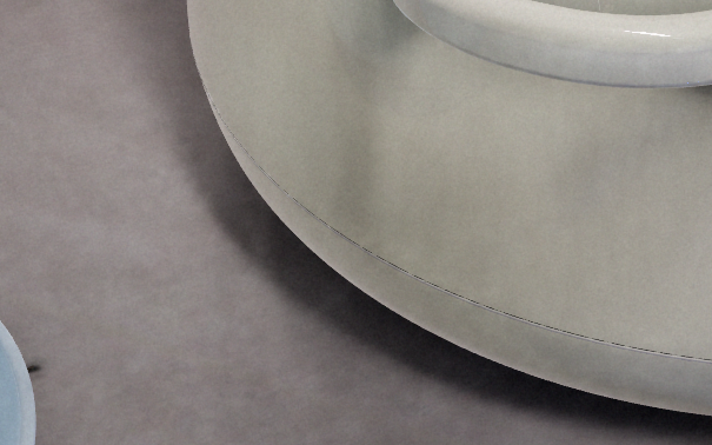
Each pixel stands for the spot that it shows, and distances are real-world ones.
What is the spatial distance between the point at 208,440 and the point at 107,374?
0.029 metres

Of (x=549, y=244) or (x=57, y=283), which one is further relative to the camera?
(x=57, y=283)

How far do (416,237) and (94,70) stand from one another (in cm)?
14.8

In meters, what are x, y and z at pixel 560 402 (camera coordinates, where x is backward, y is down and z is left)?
(-0.412, 0.036, -0.041)

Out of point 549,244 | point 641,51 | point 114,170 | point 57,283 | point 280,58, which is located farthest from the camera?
point 114,170

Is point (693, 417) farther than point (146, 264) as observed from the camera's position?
No

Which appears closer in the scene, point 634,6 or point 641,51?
point 641,51

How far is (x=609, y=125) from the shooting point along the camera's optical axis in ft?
1.131

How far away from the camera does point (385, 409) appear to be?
41.1cm

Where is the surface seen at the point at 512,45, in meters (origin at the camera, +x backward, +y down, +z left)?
(-0.302, -0.026, -0.023)

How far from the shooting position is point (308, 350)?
425 mm

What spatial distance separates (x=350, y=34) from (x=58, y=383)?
0.102 metres

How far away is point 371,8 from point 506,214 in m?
0.043

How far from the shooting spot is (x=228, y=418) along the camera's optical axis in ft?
1.345

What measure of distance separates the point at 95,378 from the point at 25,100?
3.89 inches

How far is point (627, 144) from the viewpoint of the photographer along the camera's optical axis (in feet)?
1.133

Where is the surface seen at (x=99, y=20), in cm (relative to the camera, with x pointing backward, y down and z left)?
(-51.9, -5.0, 6.4)

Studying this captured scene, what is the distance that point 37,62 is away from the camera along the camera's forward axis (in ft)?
1.658

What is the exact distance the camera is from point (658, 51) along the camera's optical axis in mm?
297

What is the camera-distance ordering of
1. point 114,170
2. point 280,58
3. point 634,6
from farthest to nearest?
point 114,170
point 280,58
point 634,6

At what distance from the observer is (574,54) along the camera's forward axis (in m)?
0.299

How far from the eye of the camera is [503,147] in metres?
0.357

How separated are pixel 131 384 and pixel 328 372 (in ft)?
0.130
